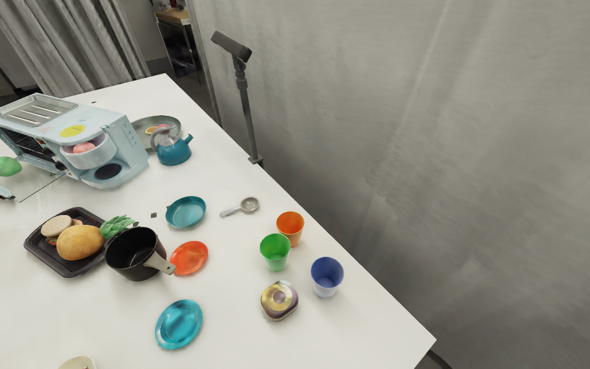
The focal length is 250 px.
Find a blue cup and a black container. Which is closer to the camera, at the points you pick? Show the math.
Blue cup: at (323, 268), depth ≈ 59.6 cm
Black container: at (135, 244), depth ≈ 65.8 cm
Depths: 59.6 < 65.8
Closer to the camera: blue cup
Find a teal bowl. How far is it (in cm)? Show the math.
Pixel: (177, 214)
Opposite edges: (165, 212), (206, 212)
Size in pixels = 206 − 165 = 41 px
True size ≈ 12.1 cm
Depth = focal length × true size / size in pixels = 250 × 12.1 / 41 = 73.8 cm
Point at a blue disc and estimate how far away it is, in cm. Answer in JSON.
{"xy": [170, 334], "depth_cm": 53.4}
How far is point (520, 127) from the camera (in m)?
0.495
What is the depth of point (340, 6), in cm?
69.1
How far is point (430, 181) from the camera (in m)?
0.711
